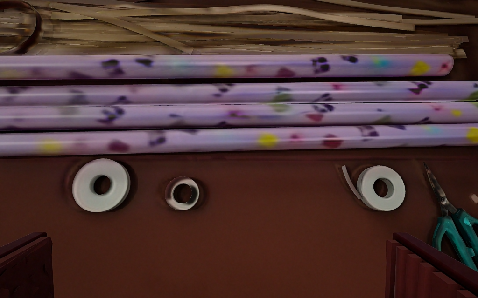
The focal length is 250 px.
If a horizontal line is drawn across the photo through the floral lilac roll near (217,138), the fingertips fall below it.
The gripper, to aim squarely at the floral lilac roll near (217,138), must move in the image up.
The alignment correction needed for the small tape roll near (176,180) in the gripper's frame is 7 cm to the left and 2 cm down.
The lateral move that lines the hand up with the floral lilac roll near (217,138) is 2 cm to the left.
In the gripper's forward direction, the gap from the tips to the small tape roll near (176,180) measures 24 cm.
